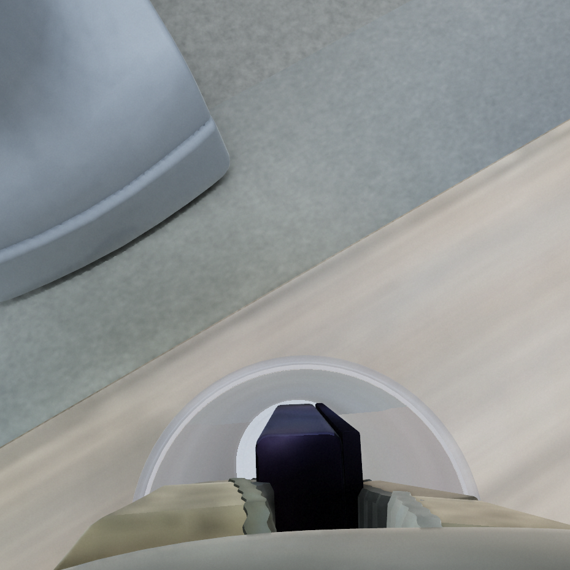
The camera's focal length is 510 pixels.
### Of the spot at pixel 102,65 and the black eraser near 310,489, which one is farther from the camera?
The spot at pixel 102,65.

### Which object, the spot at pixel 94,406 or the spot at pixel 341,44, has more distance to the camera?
The spot at pixel 341,44.

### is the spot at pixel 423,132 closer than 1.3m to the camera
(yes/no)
Yes.

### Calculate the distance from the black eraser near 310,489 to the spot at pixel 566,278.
Approx. 0.223m.

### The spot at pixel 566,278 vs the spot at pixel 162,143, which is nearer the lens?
The spot at pixel 566,278.

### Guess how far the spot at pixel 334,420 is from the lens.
Approx. 0.144m.

